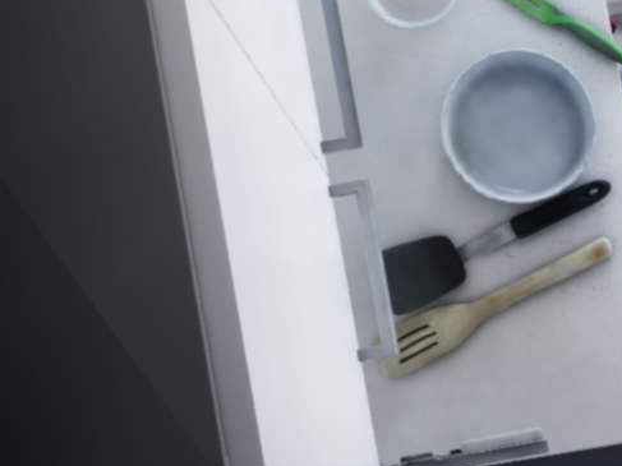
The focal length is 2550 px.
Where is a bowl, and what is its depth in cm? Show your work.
Location: (534, 129)
Endpoints: (440, 125), (596, 125)
Size in pixels = 596 − 440 = 156 px
Real size ≈ 17.7 cm
Depth = focal length × real size ÷ size in pixels = 2550 × 17.7 ÷ 156 = 289.3 cm
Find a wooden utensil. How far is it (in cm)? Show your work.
Location: (434, 336)
Endpoints: (378, 362), (609, 240)
Size in pixels = √((609 − 378)² + (362 − 240)²) = 261 px
Real size ≈ 30.0 cm
Depth = focal length × real size ÷ size in pixels = 2550 × 30.0 ÷ 261 = 293.1 cm
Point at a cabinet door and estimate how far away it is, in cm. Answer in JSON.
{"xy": [316, 377], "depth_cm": 183.7}
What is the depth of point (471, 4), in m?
2.985
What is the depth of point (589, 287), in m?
2.936
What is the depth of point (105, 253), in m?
1.380
